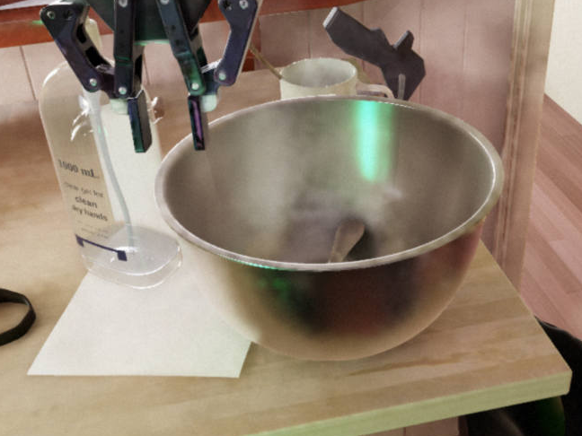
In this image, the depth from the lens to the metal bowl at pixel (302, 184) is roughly 70.5 centimetres.
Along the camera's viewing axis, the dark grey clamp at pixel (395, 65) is 97.6 centimetres out.
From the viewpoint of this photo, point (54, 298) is 68.2 centimetres away.
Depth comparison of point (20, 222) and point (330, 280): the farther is point (20, 222).
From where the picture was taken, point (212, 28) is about 109.9 centimetres away.
